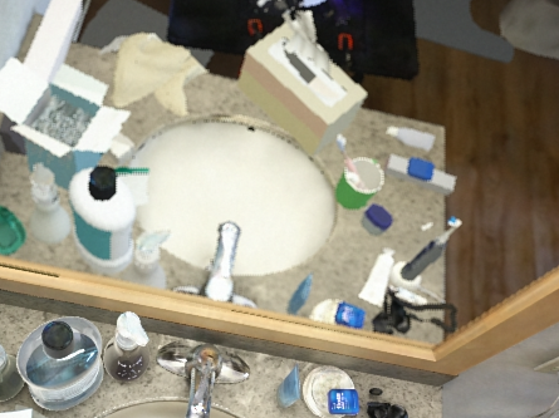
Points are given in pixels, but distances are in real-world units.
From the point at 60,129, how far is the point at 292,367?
0.688m

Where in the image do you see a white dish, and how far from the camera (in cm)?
[317,392], 118.5 cm

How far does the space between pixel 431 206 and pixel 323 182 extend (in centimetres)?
11.6

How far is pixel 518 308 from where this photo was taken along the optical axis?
89.6 cm

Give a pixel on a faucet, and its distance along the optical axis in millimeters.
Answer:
(210, 358), 1070 millimeters

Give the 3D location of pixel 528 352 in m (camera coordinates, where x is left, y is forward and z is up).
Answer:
(-0.386, 1.083, -0.223)

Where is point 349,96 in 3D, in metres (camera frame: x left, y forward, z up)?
(-0.058, 0.572, 0.094)

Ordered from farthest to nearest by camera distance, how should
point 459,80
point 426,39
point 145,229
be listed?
point 145,229
point 459,80
point 426,39

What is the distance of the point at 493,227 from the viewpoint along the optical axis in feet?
2.428

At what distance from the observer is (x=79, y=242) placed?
0.913 meters

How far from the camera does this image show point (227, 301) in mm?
1042

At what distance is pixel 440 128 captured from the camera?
23.52 inches

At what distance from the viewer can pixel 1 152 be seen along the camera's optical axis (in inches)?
28.45

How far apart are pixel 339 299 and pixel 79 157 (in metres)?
0.437

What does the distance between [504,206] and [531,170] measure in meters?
0.071

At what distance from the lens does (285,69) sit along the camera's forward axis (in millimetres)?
551

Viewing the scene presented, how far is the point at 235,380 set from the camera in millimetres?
1164

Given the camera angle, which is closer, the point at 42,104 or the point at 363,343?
the point at 42,104

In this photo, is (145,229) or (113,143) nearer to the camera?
(113,143)
